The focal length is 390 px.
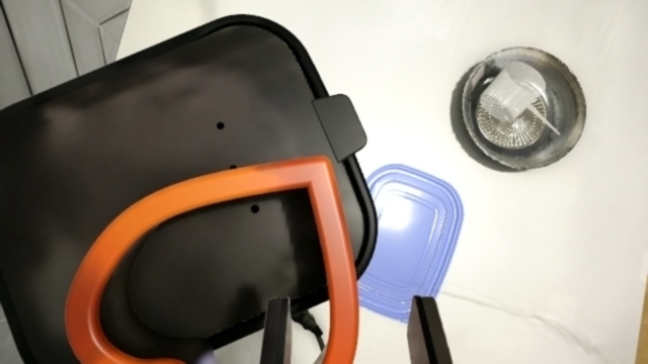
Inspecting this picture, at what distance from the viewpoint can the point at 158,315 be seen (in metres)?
0.166

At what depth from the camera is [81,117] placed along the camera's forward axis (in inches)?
6.81

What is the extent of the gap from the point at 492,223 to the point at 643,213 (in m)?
0.174

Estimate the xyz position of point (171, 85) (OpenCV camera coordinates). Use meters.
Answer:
(-0.069, -0.044, 0.174)

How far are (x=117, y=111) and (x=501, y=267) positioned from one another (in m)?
0.405

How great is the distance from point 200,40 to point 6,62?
0.742 feet

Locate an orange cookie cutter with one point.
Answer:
(104, 269)

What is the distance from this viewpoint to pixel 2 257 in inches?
6.66

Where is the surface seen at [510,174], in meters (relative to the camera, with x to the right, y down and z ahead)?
(0.211, -0.009, 0.437)

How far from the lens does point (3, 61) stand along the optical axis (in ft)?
0.972

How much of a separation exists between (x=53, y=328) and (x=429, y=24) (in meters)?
0.446

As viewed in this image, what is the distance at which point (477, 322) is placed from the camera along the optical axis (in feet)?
1.383

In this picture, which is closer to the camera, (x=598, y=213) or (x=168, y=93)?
(x=168, y=93)

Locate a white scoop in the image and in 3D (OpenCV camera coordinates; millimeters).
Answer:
(521, 81), at (202, -103, 394)

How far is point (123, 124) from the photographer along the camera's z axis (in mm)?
172

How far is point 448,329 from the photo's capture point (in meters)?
0.420

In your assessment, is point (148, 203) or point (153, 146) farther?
point (153, 146)

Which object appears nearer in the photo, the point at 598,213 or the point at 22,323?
the point at 22,323

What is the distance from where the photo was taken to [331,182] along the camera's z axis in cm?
13.1
